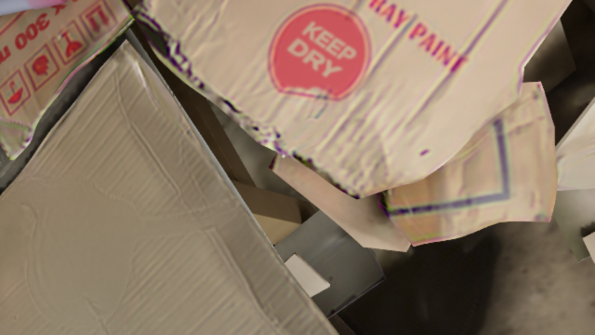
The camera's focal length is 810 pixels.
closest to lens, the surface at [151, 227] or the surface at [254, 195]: The surface at [151, 227]
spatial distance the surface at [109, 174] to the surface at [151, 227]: 0.048 m
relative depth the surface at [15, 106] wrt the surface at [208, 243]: 0.084 m
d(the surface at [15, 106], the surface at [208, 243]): 0.188 m
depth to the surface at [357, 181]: 0.491 m
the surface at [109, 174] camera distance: 0.520 m
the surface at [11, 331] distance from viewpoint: 0.539 m
